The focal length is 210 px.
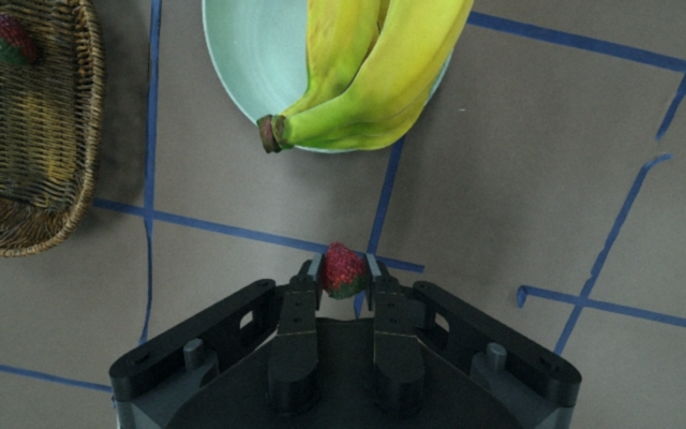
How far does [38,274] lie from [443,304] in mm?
418

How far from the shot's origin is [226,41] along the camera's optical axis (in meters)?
0.180

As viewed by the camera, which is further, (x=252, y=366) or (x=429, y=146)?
(x=429, y=146)

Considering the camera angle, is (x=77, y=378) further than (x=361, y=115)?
Yes

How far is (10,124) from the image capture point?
20.4cm

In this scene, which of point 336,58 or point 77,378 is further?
point 77,378

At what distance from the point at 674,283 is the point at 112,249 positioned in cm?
61.6

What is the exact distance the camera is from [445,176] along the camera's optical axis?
0.212 metres

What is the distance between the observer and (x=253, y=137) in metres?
0.209

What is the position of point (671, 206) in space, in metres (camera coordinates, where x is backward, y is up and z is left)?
(-0.214, 0.008, -0.333)

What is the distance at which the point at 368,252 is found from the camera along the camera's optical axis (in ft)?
0.749

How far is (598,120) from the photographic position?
20.0 cm

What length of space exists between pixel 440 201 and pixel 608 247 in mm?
186

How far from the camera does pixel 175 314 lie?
24.7 centimetres

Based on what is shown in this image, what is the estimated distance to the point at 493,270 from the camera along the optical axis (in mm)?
230

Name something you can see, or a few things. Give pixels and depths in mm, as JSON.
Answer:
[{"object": "brown wicker basket", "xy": [29, 223], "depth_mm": 215}, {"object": "red strawberry", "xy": [341, 263], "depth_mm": 134}]

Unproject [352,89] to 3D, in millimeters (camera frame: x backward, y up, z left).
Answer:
(-100, 59, -4)

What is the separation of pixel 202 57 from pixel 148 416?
25.7 centimetres
